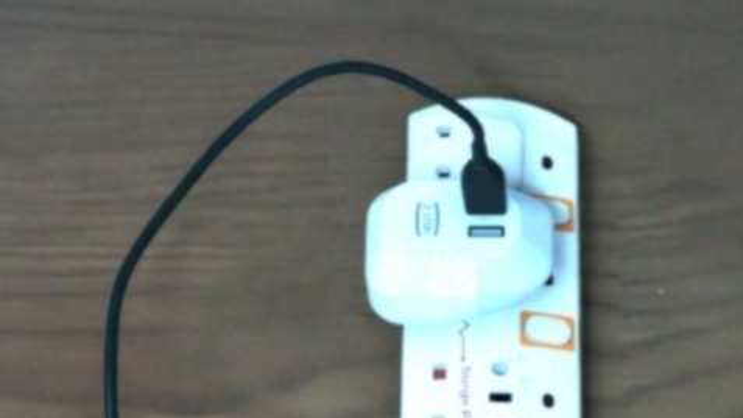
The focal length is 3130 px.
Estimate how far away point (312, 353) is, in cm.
117.1
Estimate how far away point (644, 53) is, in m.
1.252
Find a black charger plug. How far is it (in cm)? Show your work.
Position in the image: (483, 186)
Endpoints: (461, 178), (506, 178)
Span in pixels = 506 - 461 = 45 px
Physical span ~ 1.6 cm
Depth = focal length * physical span / span in pixels = 3130 * 1.6 / 45 = 111.3 cm
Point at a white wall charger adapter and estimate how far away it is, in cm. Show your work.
Position in the image: (419, 250)
Endpoints: (366, 251), (552, 251)
Span in pixels = 552 - 366 = 186 px
Physical span ~ 6.8 cm
Depth = focal length * physical span / span in pixels = 3130 * 6.8 / 186 = 114.4 cm
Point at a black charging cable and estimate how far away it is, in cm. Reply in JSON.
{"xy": [360, 66], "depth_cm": 106.8}
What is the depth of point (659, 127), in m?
1.232
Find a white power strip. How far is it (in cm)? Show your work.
Position in the image: (464, 393)
Endpoints: (403, 349), (581, 349)
Span in pixels = 581 - 403 = 178 px
Physical span ~ 6.5 cm
Depth = focal length * physical span / span in pixels = 3130 * 6.5 / 178 = 114.3 cm
